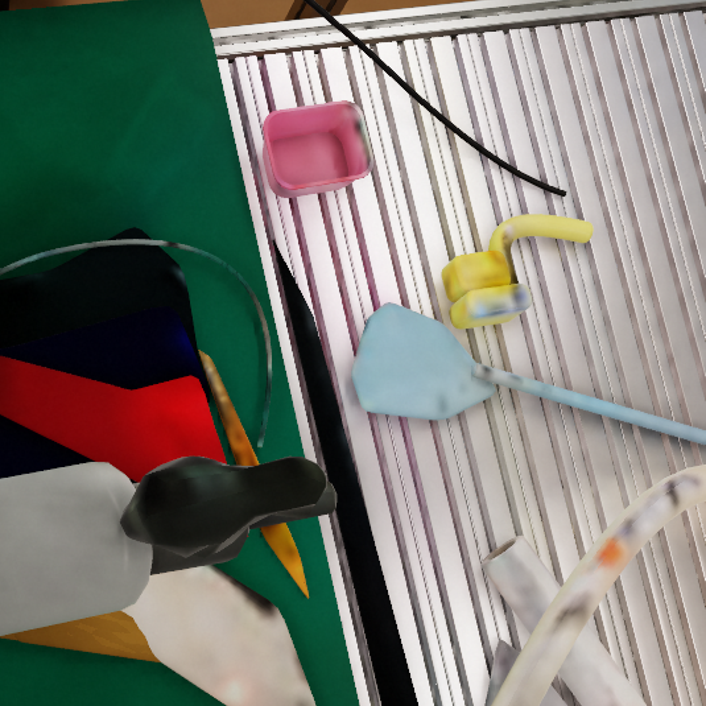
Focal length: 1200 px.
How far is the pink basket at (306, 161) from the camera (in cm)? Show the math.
Real size ≈ 10.2 cm
Edge pixels: (262, 157), (369, 139)
Apparent size = √((369 - 262)² + (157 - 139)²) = 109 px
Distance from the camera = focal length × real size / apparent size = 1200 × 10.2 / 109 = 112.3 cm
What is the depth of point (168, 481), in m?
0.557
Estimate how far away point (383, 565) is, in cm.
111.7
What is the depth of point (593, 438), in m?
1.185
